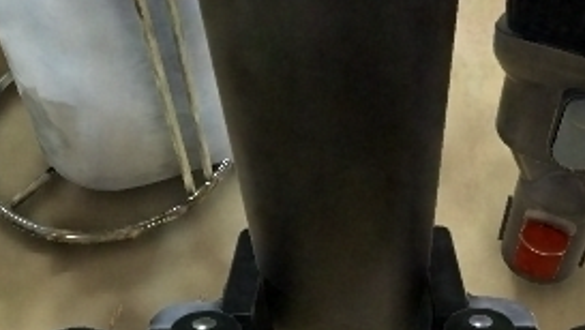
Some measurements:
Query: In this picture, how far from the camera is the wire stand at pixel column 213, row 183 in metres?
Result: 0.396
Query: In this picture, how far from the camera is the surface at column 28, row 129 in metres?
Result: 0.429
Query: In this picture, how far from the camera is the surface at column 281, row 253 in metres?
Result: 0.155
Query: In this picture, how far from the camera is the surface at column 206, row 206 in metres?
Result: 0.397
